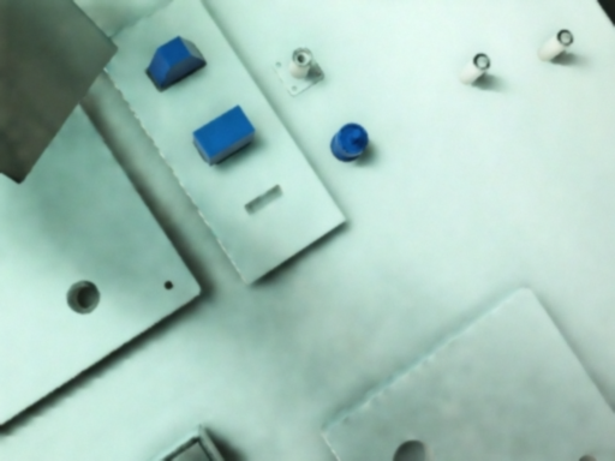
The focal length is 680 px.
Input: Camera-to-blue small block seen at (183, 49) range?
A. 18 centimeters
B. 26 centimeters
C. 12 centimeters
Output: B
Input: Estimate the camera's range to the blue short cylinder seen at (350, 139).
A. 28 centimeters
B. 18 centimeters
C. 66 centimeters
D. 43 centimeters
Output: A
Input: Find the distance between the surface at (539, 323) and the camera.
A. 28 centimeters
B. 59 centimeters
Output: A
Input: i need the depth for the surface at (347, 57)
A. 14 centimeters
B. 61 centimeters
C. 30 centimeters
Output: C
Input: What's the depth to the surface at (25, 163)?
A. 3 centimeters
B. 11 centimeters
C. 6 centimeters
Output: B
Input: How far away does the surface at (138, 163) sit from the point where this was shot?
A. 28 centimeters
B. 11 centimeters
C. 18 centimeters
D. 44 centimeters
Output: A
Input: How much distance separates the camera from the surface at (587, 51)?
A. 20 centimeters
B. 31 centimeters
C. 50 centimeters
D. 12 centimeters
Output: B
